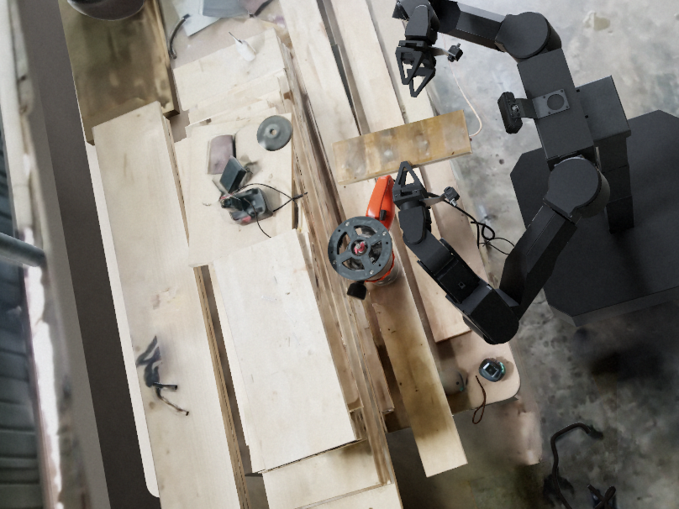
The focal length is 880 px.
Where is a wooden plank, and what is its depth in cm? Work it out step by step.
Position in the image: (370, 149)
Edges: (334, 164), (468, 131)
Apparent size = √((468 − 334)² + (164 − 131)²) = 138 px
Actual size ≈ 31.3 cm
Distance = focal length × actual size / apparent size = 880 × 31.3 / 138 = 199.6 cm
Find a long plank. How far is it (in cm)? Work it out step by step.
Position in the image: (392, 313)
Edges: (390, 359), (429, 346)
Apparent size = √((429 − 390)² + (359 − 346)²) = 41 px
Actual size ≈ 11.1 cm
Distance = focal length × actual size / apparent size = 880 × 11.1 / 41 = 238.2 cm
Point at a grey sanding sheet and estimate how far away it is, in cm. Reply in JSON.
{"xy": [231, 2], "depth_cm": 285.5}
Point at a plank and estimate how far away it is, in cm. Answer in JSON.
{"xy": [152, 263], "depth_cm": 258.6}
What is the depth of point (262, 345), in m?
2.11
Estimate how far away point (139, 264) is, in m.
2.60
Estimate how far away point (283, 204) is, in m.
2.29
